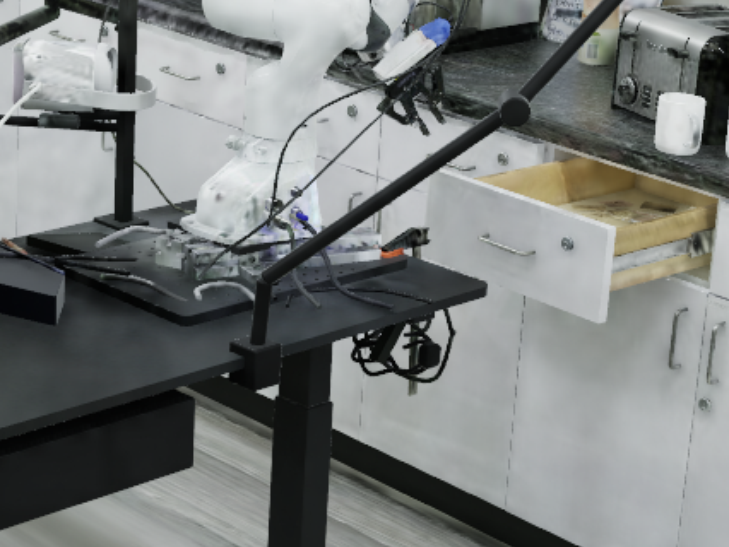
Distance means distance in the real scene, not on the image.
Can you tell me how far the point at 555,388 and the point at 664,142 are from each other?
0.537m

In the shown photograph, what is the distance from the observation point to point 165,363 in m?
2.817

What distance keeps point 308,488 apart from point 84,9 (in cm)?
86.5

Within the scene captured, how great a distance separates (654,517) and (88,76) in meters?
1.268

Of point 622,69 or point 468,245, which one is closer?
point 468,245

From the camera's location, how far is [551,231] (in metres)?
3.390

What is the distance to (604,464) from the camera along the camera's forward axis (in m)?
3.774

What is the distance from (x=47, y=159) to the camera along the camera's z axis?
16.012ft

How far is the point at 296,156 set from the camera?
3.165 m

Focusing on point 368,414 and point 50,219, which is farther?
point 50,219

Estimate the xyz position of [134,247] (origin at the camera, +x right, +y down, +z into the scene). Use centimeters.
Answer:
(-35.2, -4.1, 323.8)

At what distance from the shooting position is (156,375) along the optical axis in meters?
2.774

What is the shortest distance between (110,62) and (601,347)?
3.302 feet

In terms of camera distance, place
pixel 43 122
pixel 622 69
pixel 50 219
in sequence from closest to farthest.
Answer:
pixel 43 122
pixel 622 69
pixel 50 219

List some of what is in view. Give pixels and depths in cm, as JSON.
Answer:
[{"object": "cabinet door", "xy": [635, 431], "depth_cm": 370.7}]

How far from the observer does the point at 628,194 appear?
12.702 ft

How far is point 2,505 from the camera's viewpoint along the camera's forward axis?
2.687 meters

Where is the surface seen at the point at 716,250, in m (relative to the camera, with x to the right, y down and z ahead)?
(0.581, -0.038, 3.510)
